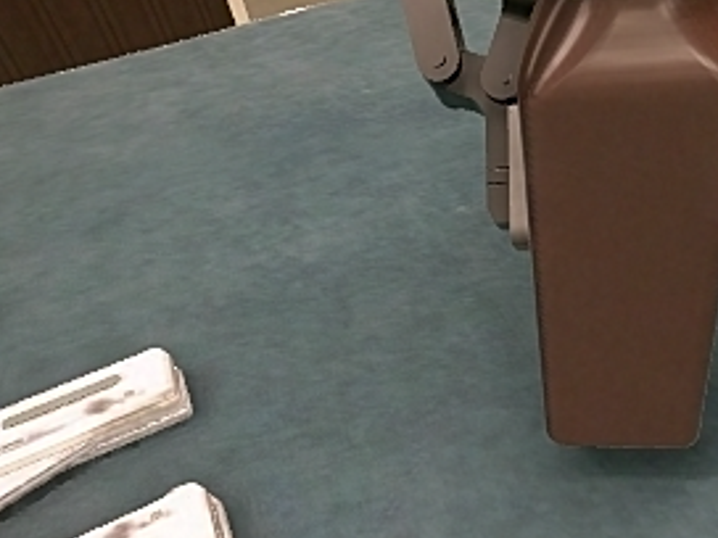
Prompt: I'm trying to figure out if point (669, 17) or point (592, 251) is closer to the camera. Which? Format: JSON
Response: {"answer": "point (669, 17)"}

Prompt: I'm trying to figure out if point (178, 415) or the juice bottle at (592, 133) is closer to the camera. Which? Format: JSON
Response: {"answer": "juice bottle at (592, 133)"}

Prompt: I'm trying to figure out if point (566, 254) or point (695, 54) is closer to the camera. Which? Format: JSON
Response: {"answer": "point (695, 54)"}

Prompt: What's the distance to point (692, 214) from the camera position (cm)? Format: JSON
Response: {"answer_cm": 15.2}

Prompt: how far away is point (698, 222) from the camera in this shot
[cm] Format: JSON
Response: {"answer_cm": 15.2}

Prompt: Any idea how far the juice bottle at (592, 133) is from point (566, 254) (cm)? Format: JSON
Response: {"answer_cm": 3.3}

